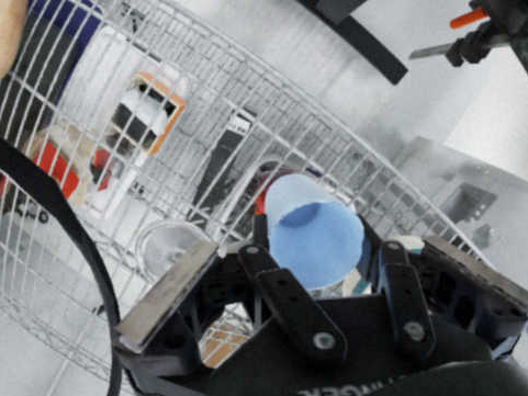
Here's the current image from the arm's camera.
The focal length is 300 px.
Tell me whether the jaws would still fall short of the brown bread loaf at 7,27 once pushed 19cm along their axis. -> No.
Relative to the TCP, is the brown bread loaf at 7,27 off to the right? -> No.
